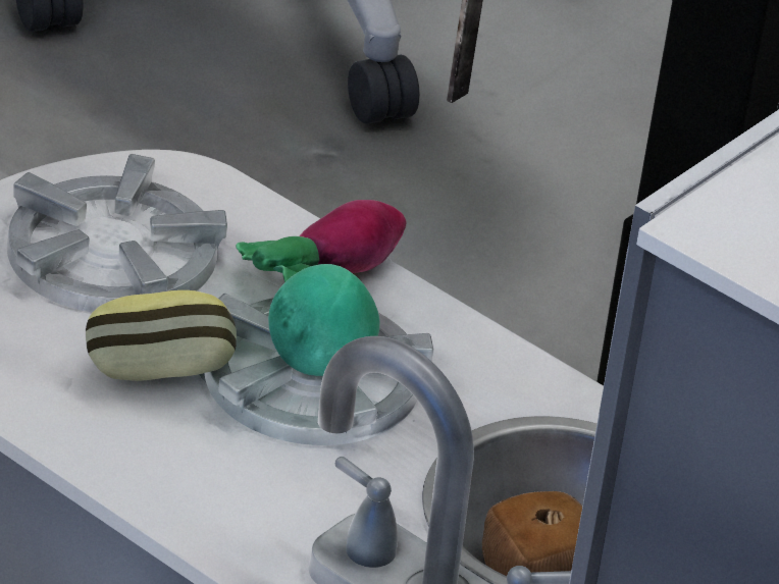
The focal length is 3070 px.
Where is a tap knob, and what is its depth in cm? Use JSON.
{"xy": [373, 516], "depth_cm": 170.2}
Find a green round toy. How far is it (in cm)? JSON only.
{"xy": [334, 300], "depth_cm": 181.2}
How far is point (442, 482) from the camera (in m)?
1.648
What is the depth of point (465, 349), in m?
1.910
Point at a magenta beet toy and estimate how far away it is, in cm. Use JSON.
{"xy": [351, 249], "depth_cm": 191.3}
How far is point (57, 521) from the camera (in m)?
1.802
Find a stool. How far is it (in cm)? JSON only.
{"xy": [381, 94], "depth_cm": 285.1}
